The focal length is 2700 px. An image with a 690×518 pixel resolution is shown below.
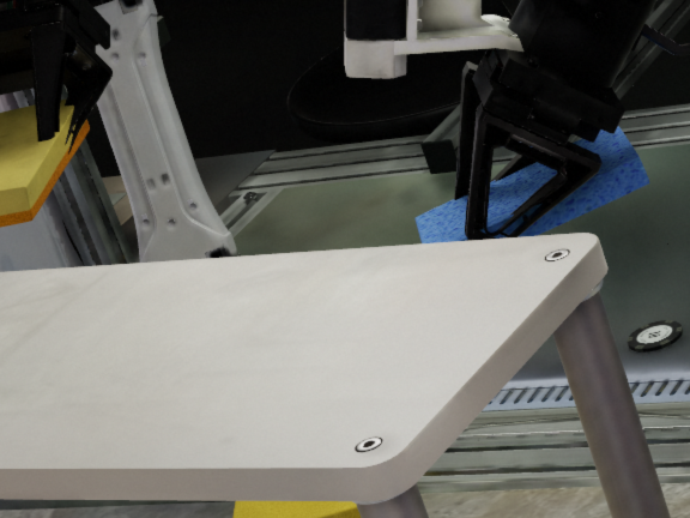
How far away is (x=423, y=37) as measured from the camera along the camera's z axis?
1.37 meters

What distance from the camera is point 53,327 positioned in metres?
1.31

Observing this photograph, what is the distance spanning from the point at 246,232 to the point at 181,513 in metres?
0.50

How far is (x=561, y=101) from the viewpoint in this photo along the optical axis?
1346 mm

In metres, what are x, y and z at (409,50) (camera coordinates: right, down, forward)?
(0.032, -0.105, 1.368)

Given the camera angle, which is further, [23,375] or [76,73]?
[76,73]

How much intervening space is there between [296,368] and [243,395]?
26 millimetres

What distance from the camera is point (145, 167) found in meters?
1.84

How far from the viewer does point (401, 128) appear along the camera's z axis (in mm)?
2944

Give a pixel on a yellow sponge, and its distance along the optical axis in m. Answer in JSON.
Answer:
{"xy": [13, 157], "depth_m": 1.492}

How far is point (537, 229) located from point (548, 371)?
542mm

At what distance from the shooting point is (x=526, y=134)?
1345 mm

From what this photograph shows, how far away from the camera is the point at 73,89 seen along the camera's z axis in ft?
5.07

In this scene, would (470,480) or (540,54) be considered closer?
(540,54)

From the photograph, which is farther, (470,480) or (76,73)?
(470,480)

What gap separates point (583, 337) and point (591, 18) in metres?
0.23

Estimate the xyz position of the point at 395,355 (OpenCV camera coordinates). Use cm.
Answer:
(2.2, 4.1, 114.4)

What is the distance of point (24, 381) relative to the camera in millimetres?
1255
